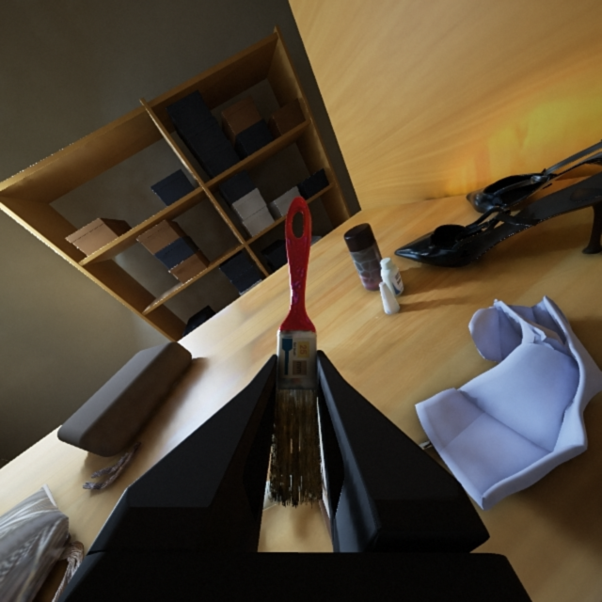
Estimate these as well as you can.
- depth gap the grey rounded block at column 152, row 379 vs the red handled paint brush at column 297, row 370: 35 cm
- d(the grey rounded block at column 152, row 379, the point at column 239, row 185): 117 cm
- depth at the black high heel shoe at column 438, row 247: 32 cm
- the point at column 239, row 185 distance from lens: 119 cm
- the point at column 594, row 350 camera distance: 16 cm
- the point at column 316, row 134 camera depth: 125 cm
